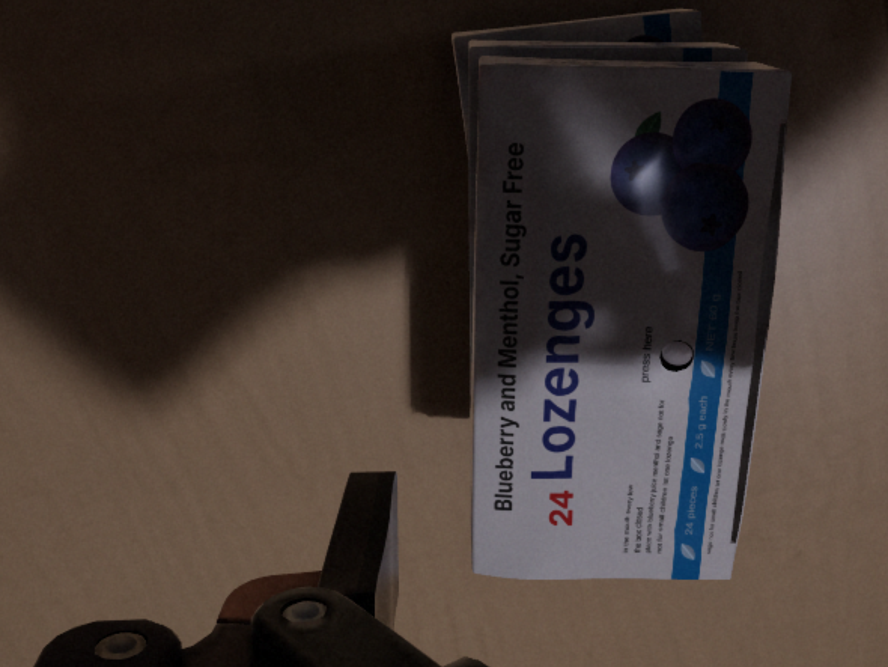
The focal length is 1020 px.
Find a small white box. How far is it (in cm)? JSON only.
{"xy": [653, 390], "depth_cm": 23.1}
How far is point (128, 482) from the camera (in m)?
0.341
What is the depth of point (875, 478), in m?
0.342
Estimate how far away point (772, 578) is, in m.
0.355
